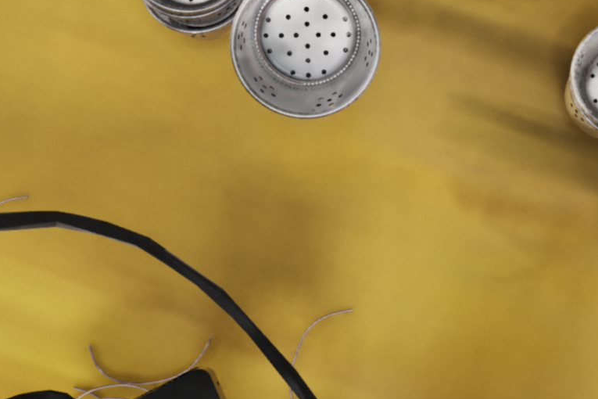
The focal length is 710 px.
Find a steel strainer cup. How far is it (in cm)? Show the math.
Position in the image: (365, 37)
Edges: (237, 10), (372, 78)
Size in pixels = √((372 − 237)² + (78 − 10)²) = 151 px
Real size ≈ 7.4 cm
Depth = focal length × real size / size in pixels = 710 × 7.4 / 151 = 34.8 cm
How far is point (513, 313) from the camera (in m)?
0.457
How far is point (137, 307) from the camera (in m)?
0.445
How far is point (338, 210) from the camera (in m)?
0.468
